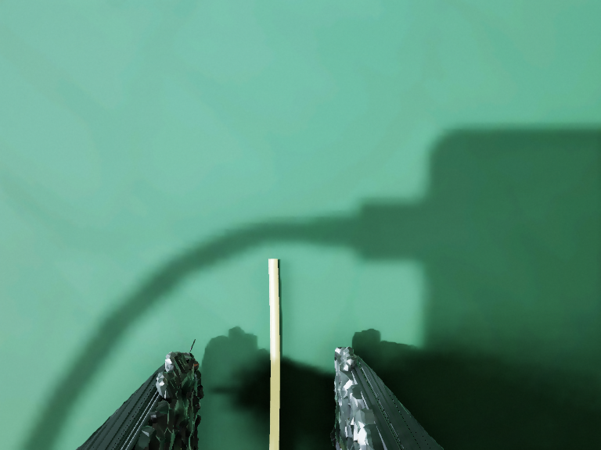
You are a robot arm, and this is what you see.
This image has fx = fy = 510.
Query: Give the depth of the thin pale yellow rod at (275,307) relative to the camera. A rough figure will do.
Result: 4 inches
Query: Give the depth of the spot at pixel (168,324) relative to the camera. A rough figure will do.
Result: 4 inches
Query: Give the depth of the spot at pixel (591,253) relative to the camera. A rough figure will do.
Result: 4 inches
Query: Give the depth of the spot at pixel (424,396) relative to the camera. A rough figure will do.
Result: 4 inches
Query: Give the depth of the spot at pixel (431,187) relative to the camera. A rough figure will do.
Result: 4 inches
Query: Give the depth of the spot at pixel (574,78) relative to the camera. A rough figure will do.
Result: 5 inches
